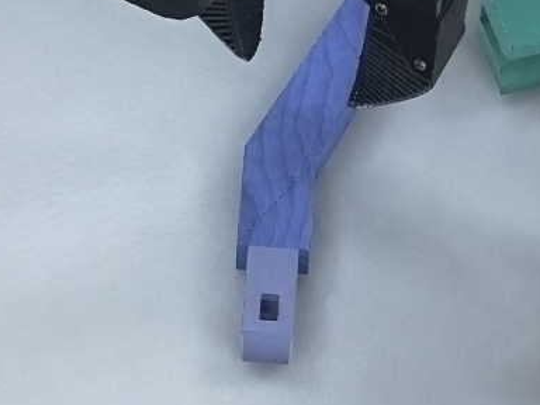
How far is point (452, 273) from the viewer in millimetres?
671

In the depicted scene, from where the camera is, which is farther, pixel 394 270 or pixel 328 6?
pixel 328 6

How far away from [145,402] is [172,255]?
0.195 feet

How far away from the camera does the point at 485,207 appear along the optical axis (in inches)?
27.03

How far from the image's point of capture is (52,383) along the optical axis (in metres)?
0.642

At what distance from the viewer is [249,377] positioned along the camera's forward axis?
0.646 metres

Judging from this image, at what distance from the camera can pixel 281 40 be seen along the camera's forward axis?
724 millimetres

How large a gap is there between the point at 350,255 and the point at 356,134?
0.174 feet

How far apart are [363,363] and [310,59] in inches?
4.74

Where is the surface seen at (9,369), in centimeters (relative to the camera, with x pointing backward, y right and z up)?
(-64.4, -9.1, -5.8)

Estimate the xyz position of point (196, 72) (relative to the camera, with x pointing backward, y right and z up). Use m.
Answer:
(-0.714, -0.028, 0.050)

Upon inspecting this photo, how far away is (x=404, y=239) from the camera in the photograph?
0.678 metres

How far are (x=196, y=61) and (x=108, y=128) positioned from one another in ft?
0.150

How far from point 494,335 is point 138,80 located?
16.9 centimetres

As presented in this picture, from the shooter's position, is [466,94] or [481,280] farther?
[466,94]

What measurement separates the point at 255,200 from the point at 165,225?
0.122 feet

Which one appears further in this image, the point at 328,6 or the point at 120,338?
the point at 328,6

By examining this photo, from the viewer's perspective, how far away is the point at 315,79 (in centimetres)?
69.2

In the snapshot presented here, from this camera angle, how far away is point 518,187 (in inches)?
27.23

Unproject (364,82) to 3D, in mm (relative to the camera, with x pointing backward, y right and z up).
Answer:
(-630, 32, 41)

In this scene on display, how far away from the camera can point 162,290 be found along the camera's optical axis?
26.09 inches
